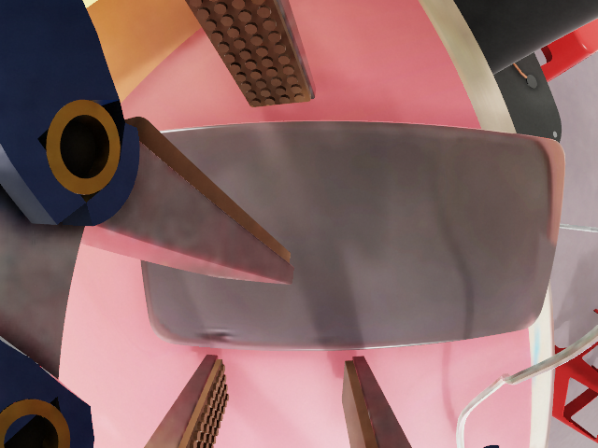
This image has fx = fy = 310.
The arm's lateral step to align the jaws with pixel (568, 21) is 257 millimeters right.
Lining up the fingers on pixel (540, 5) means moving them 220 millimeters right and 244 millimeters up.
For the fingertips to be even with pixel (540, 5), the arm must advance 93 millimeters.
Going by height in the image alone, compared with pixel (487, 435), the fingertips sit higher.
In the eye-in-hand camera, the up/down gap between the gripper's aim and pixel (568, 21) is 238 millimeters up.
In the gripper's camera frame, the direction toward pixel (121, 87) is up.
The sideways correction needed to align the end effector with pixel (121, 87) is 64 millimeters left.
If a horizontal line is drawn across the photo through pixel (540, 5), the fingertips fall below it.
